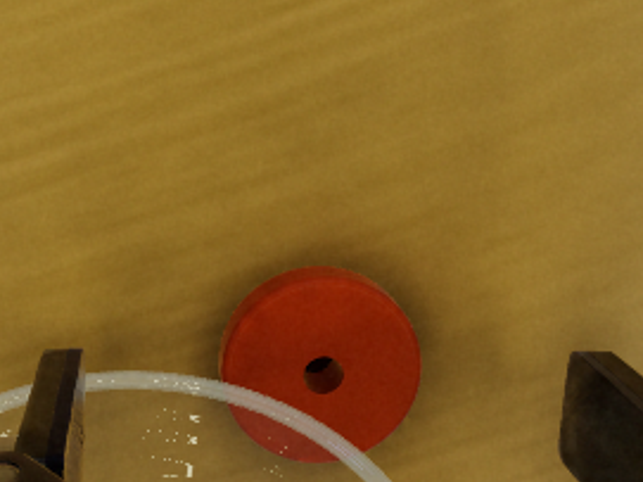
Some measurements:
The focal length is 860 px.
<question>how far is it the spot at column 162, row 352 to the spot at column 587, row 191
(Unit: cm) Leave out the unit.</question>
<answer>8.7</answer>
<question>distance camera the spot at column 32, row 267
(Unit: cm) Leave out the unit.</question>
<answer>15.8</answer>
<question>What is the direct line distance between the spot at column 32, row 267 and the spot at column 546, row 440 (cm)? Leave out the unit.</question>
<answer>11.0</answer>
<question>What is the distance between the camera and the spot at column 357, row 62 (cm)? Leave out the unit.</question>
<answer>15.9</answer>
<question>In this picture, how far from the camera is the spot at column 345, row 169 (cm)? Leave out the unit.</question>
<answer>16.4</answer>
